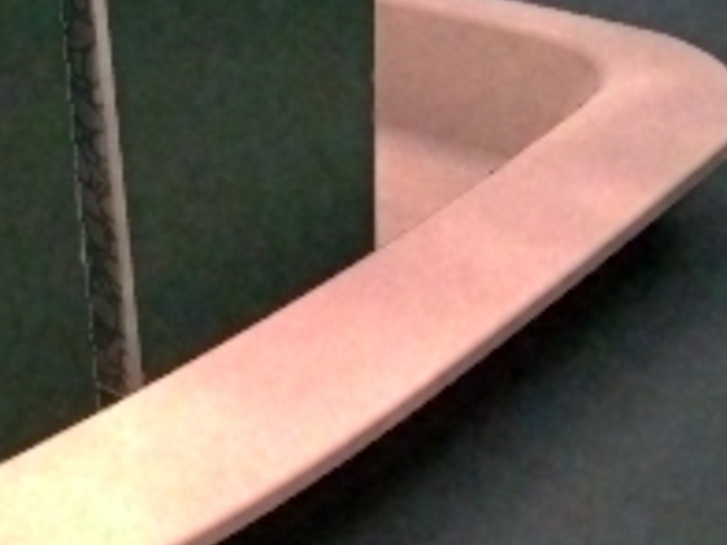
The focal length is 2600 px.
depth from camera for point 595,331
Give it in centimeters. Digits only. 18.5
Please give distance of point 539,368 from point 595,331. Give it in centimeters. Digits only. 0.7
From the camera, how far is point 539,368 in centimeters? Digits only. 18.0
